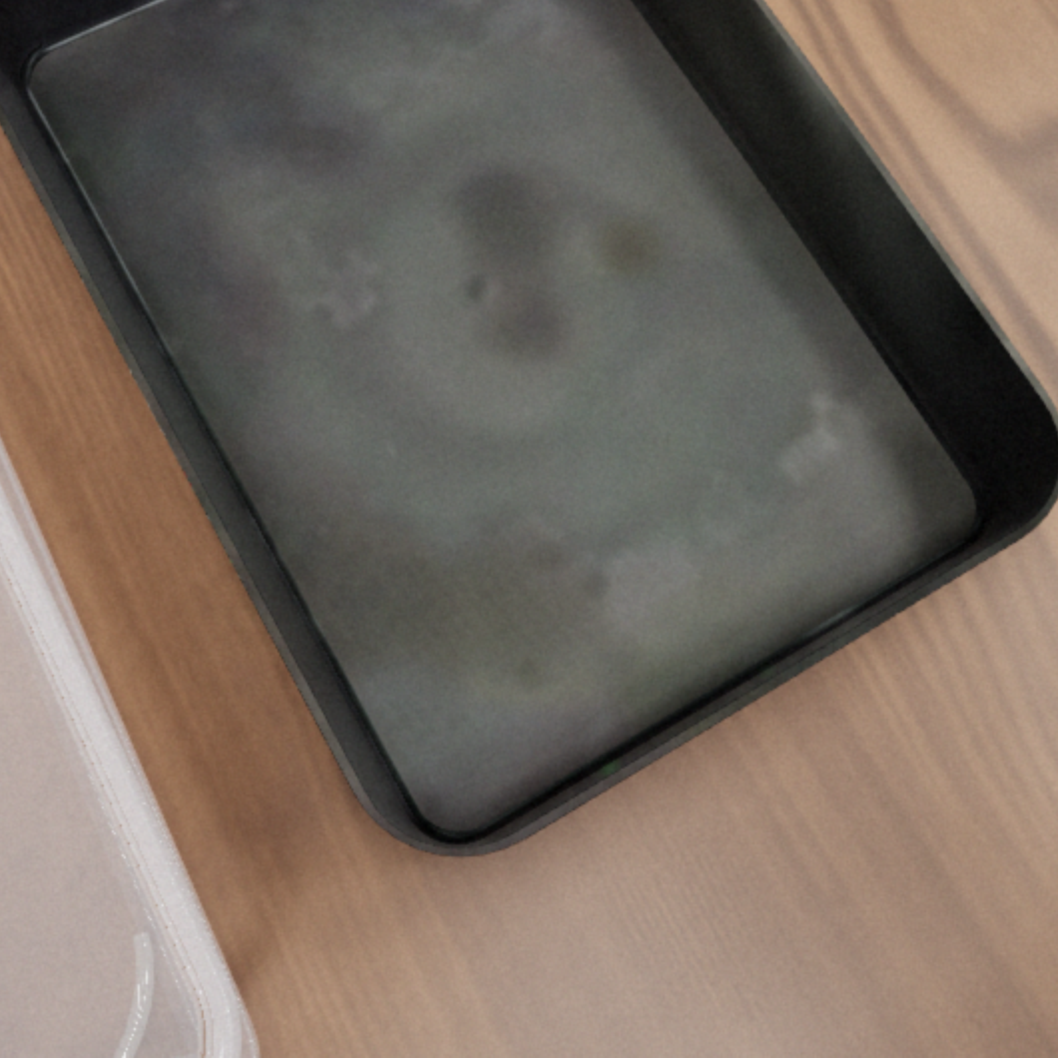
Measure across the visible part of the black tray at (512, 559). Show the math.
Real size: about 19.3 cm
Edges: (163, 433), (824, 83)
Size in the image = sqrt((824 - 163)^2 + (433 - 83)^2) = 748 px
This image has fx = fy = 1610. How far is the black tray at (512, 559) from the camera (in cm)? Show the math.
Distance = focal length * real size / size in the image = 1610 * 19.3 / 748 = 41.5 cm
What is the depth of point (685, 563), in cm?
41.4
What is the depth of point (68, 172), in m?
0.447
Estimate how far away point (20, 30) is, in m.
0.453
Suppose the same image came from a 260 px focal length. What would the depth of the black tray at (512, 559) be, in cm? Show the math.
Distance = focal length * real size / size in the image = 260 * 19.3 / 748 = 6.7 cm
